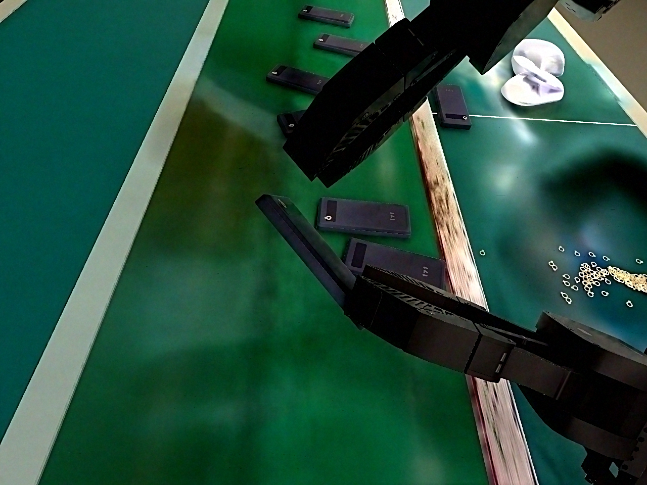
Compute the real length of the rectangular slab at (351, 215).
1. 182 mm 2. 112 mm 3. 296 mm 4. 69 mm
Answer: 2.
